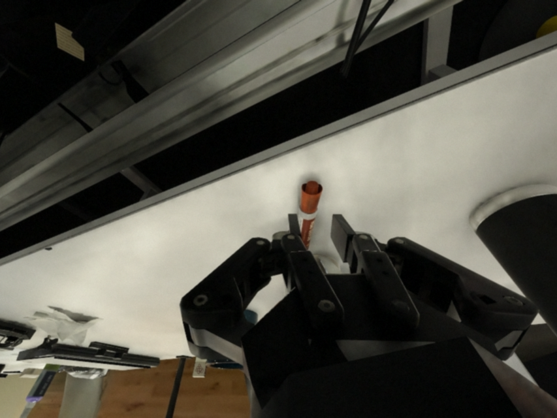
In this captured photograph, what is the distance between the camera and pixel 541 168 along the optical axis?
7.32 inches

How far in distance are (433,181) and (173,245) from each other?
0.29 meters

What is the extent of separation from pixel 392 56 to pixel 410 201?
32.66 inches

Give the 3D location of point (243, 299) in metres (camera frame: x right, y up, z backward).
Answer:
(-0.018, -0.046, -0.106)

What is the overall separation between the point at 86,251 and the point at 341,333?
1.119ft

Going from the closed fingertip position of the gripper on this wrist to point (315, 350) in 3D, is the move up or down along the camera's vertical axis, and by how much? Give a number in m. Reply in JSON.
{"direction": "down", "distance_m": 0.030}

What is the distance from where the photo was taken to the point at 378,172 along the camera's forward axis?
18.6 centimetres

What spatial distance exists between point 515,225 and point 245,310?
42.9cm

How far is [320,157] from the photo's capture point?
0.569ft

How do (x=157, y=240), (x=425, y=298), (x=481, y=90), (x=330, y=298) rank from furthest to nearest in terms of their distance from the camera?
(x=157, y=240)
(x=481, y=90)
(x=425, y=298)
(x=330, y=298)

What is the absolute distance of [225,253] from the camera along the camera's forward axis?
28.1 centimetres

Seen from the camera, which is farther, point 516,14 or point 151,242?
point 516,14

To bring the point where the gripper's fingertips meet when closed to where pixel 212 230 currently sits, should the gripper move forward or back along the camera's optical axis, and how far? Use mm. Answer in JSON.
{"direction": "forward", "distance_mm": 71}

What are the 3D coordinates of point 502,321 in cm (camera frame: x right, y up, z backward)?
(8.1, -4.1, -7.7)

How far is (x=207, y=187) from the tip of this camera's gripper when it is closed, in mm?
104

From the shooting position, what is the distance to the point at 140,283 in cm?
34.7

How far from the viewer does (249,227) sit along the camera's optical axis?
24.1 centimetres

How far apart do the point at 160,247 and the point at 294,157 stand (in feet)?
0.69

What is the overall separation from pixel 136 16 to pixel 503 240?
105.1 cm

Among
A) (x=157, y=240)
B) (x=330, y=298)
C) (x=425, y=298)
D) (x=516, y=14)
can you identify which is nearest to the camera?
(x=330, y=298)

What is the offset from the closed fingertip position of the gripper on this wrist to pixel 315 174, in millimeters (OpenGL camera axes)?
(4, 43, -13)

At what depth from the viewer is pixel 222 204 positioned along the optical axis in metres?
0.21

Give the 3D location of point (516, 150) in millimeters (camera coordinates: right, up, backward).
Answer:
(191, 47, -172)

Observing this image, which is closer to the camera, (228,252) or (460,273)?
(460,273)

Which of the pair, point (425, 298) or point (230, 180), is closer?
point (425, 298)

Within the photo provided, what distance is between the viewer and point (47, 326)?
501 mm

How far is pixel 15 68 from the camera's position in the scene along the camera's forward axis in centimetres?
77.2
